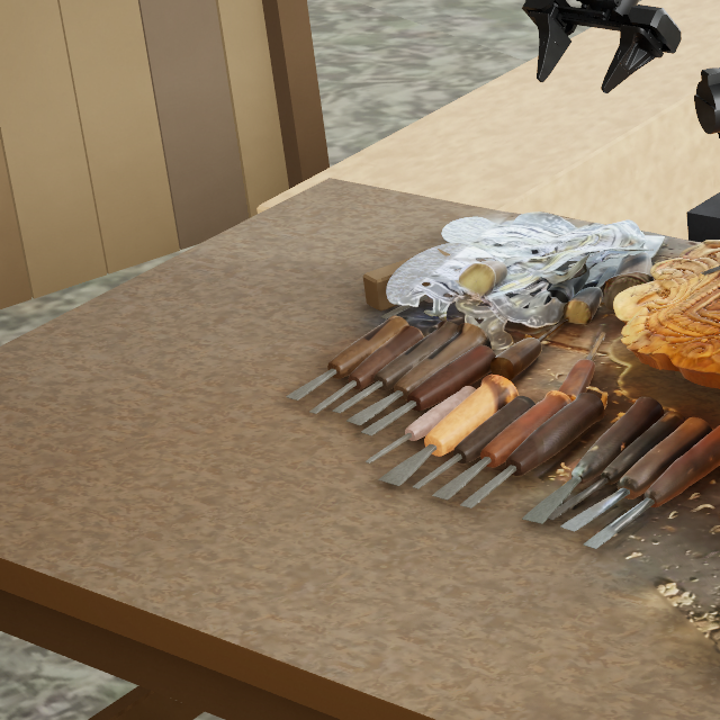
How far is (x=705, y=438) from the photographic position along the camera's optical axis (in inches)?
95.37

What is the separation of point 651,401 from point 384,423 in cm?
28.9

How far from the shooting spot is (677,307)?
8.595 feet

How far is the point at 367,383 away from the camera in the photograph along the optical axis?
8.828 feet

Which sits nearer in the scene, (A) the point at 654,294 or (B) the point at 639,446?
(B) the point at 639,446

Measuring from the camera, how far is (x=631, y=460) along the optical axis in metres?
2.427

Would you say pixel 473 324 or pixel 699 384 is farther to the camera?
pixel 473 324

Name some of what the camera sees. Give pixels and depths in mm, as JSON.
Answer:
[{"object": "narrow chisel", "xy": [506, 363], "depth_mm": 2657}]

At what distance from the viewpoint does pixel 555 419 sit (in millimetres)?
2503

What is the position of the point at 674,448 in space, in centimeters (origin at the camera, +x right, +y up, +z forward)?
(31.3, -8.8, 242.0)

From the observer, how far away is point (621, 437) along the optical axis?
245.5 cm

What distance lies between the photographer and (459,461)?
8.192 feet

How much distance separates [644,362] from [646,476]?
224 millimetres

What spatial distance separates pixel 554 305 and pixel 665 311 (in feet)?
0.629

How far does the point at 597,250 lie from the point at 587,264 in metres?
0.021

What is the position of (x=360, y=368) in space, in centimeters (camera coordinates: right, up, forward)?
(0.1, -0.9, 269.5)

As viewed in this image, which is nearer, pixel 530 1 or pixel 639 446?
pixel 639 446

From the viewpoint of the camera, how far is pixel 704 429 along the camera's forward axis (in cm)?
245.1
